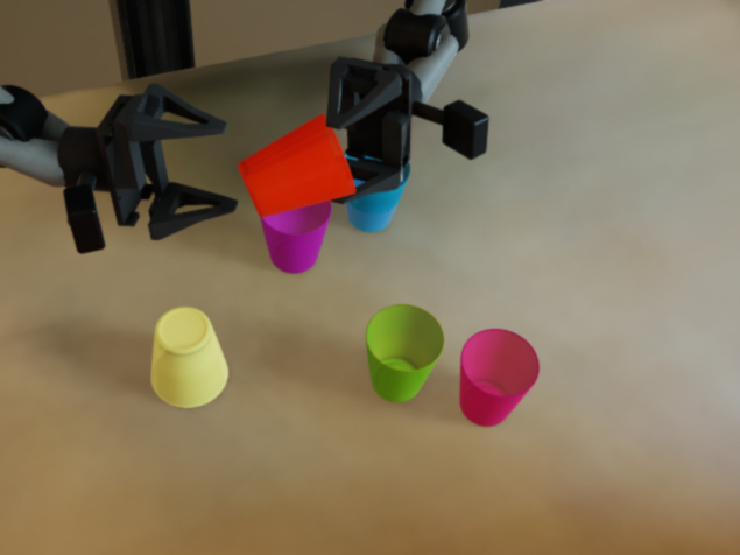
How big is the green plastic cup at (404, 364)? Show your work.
Actual size: about 10.0 cm
Edges: (404, 304), (404, 400)
Size in the image = 400 - 304 = 96 px
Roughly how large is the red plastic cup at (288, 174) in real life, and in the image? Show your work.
Actual size: about 8.9 cm
Edges: (248, 192), (343, 151)
Size in the image = sqrt((343 - 248)^2 + (192 - 151)^2) = 103 px
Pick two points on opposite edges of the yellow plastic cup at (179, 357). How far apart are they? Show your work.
Actual size: about 6.9 cm
Edges: (152, 357), (223, 357)
Size in the image = 223 - 152 = 71 px
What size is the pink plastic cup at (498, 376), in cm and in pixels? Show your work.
Actual size: about 9.9 cm
Edges: (497, 424), (501, 329)
Size in the image = sqrt((501 - 497)^2 + (424 - 329)^2) = 95 px
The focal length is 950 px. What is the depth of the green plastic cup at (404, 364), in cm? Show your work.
Distance = focal length * actual size / size in the image = 950 * 10.0 / 96 = 99.0 cm
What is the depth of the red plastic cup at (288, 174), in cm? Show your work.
Distance = focal length * actual size / size in the image = 950 * 8.9 / 103 = 82.1 cm
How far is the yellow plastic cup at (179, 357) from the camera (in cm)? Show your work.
Distance = focal length * actual size / size in the image = 950 * 6.9 / 71 = 92.3 cm
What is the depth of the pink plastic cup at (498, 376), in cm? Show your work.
Distance = focal length * actual size / size in the image = 950 * 9.9 / 95 = 99.0 cm
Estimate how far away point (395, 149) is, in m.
0.90
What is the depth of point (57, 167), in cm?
82.4
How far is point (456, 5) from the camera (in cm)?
97.8
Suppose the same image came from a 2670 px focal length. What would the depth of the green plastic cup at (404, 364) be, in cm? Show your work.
Distance = focal length * actual size / size in the image = 2670 * 10.0 / 96 = 278.1 cm
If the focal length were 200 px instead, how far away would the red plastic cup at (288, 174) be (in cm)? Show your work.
Distance = focal length * actual size / size in the image = 200 * 8.9 / 103 = 17.3 cm
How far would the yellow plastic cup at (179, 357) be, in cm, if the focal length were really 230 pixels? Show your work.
Distance = focal length * actual size / size in the image = 230 * 6.9 / 71 = 22.4 cm
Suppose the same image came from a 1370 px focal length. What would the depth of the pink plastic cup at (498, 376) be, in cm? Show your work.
Distance = focal length * actual size / size in the image = 1370 * 9.9 / 95 = 142.8 cm
